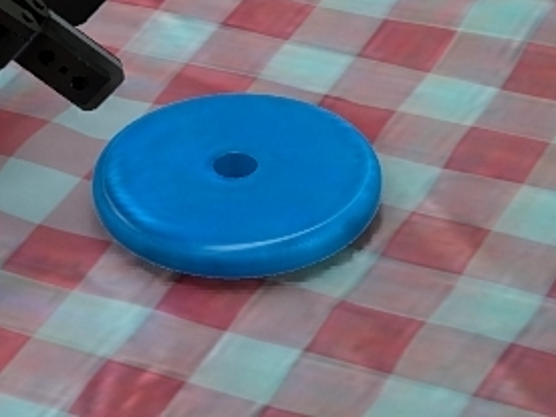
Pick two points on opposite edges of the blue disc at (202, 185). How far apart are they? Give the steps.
Real size ~ 10.7 cm
Opposite edges: (91, 185), (382, 185)
Size in pixels = 382 - 91 = 291 px
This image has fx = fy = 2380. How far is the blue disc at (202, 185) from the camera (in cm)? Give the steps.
Depth = focal length * real size / size in pixels = 2380 * 10.7 / 291 = 87.5 cm
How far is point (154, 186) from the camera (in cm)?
88.3
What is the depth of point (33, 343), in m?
0.837
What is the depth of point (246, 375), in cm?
81.2
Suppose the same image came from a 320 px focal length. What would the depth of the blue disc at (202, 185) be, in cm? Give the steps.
Depth = focal length * real size / size in pixels = 320 * 10.7 / 291 = 11.8 cm
